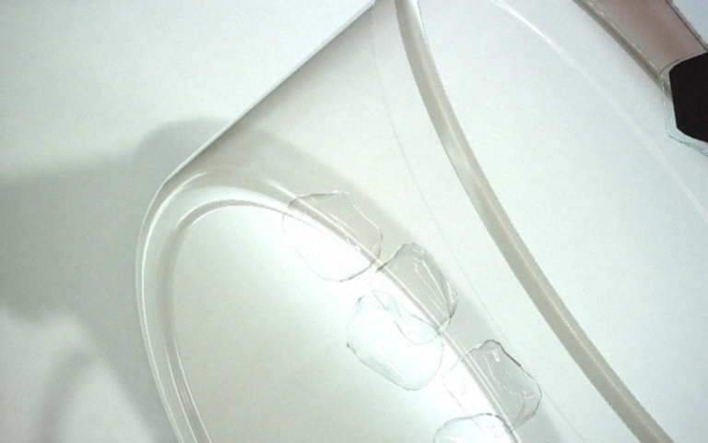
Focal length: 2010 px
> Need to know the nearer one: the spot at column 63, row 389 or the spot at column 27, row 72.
the spot at column 63, row 389
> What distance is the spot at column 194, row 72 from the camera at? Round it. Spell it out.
forty-five centimetres
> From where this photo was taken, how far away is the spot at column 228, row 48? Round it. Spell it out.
forty-seven centimetres
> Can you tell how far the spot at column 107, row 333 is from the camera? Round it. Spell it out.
thirty-five centimetres
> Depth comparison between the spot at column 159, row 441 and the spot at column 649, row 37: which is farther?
the spot at column 649, row 37
